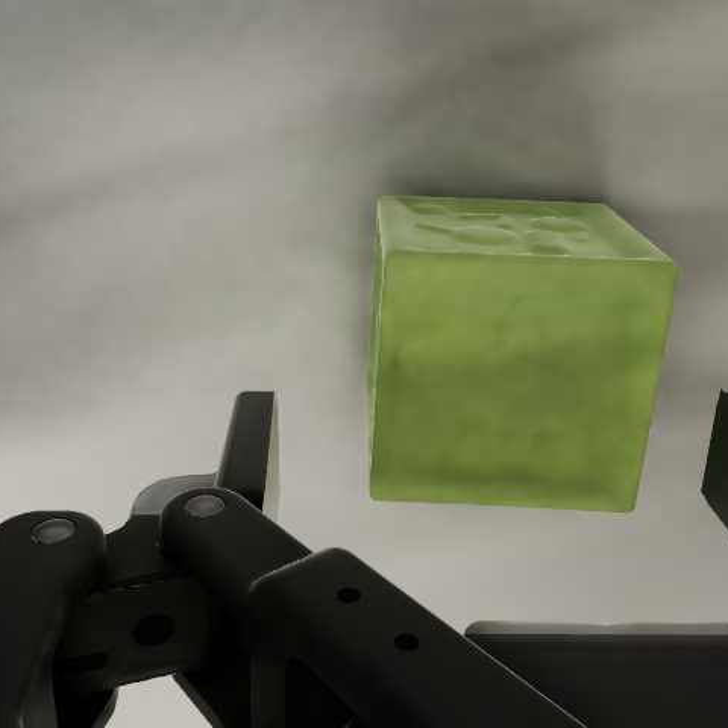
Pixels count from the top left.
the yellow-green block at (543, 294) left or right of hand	right
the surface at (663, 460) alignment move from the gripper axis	right: 6.1 cm, then down: 4.1 cm
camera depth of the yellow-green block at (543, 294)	16.7 cm
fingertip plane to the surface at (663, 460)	5.7 cm
